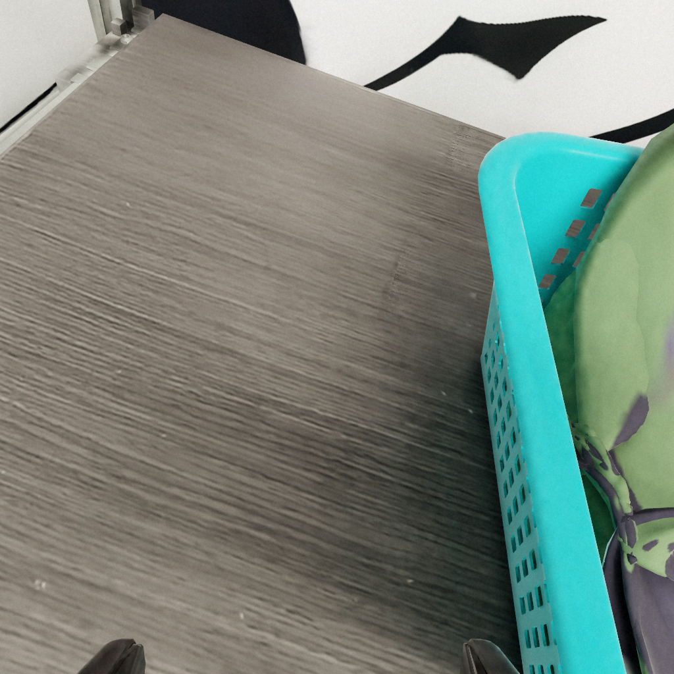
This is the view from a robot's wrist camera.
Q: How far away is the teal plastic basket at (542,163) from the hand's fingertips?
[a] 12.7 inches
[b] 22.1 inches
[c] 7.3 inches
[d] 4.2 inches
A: [c]
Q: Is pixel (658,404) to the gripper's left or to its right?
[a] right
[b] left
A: [a]
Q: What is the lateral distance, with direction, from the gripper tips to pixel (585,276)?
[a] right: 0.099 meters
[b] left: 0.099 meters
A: [a]
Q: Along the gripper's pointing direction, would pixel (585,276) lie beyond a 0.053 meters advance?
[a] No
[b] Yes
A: [b]
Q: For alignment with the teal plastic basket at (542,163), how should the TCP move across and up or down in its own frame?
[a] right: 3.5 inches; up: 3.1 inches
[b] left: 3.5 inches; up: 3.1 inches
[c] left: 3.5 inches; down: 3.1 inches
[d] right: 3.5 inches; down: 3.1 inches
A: [a]
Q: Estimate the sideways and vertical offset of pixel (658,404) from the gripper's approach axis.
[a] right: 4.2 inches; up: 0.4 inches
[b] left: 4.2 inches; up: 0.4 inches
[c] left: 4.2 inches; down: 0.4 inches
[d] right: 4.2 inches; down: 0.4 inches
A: [a]
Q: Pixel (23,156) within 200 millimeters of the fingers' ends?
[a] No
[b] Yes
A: [a]
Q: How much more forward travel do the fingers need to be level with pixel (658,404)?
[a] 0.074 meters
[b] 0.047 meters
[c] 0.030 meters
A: [a]
